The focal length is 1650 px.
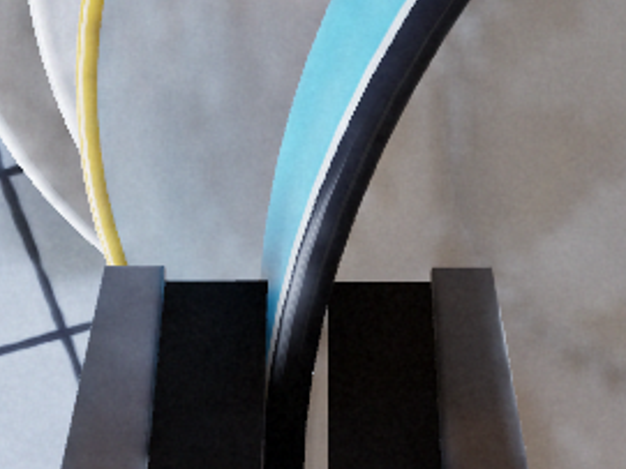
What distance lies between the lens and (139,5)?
0.192 m

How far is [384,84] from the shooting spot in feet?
0.344

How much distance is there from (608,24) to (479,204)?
0.080 feet

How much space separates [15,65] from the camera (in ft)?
0.949

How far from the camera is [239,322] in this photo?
11.8 cm

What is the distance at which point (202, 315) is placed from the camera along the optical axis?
11.8cm

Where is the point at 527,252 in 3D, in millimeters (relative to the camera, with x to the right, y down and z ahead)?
(24, 2, 187)

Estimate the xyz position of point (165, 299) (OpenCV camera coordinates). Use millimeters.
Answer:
(-11, 5, 119)

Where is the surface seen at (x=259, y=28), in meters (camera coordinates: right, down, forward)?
(-0.007, -0.028, 0.225)

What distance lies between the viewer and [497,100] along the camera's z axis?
0.581ft

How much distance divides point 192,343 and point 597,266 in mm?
84

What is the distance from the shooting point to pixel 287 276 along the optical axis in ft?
0.367

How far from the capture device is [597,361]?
0.195 metres

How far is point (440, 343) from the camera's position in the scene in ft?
0.379
